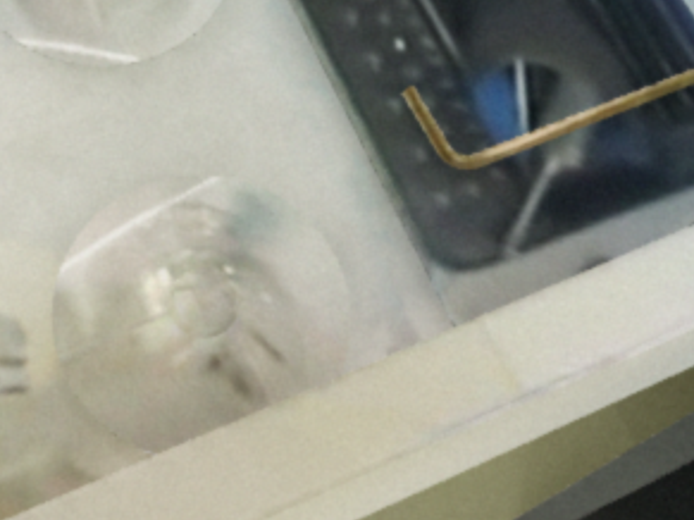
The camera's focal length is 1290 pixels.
Need to know if the point at (x=502, y=409) is further from the camera than the point at (x=566, y=265). Return a boolean. false
Does the point at (x=170, y=98) fall at a range of less than 40 cm from the camera? Return a boolean. true
How far from the camera would you say the point at (x=246, y=84) is? Use a full sentence. From the lens, the point at (x=246, y=84) is about 23.3 cm away.
Estimate the distance from the camera to the point at (x=657, y=94). Use a full sentence. Relative to the camera, the point at (x=657, y=94) sits at a depth of 23.3 cm.
From this vantage point, how far off is the point at (x=251, y=273)? Use a full sentence. The camera's distance to the point at (x=251, y=273) comes out to 21.4 cm.
